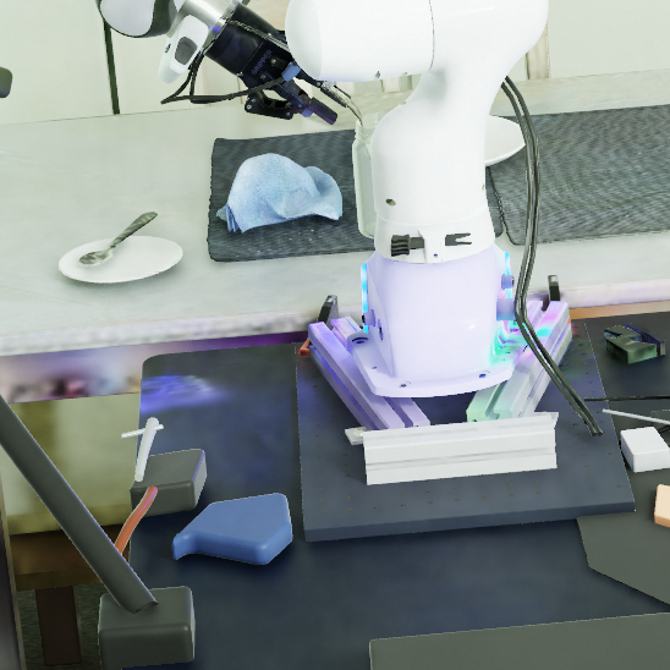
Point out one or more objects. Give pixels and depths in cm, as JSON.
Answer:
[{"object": "blue towel", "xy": [292, 186], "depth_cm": 363.0}, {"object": "spoon", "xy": [87, 259], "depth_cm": 353.4}, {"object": "flat blue block", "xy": [223, 523], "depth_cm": 287.9}, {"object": "small white plate", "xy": [135, 261], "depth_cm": 353.2}]

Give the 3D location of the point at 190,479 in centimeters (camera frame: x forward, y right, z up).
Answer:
(295.8, -13.7, -13.7)

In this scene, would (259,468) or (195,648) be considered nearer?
(195,648)

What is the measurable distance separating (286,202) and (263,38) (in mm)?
209

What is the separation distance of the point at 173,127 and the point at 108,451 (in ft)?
1.47

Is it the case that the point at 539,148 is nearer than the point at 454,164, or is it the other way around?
the point at 454,164

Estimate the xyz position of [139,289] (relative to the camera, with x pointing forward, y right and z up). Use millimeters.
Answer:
(3463, -215, 51)

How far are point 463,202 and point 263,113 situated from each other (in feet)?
2.39

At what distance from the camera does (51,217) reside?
3.71m

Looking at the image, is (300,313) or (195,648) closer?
(195,648)

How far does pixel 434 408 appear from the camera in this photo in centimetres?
311.0

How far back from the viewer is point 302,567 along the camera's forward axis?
9.290 ft

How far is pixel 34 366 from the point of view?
3.42m

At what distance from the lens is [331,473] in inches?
117.54

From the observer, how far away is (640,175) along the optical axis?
3.67m

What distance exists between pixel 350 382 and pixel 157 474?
0.24m

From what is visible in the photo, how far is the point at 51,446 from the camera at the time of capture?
3841 mm

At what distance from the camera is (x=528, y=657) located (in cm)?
258.9
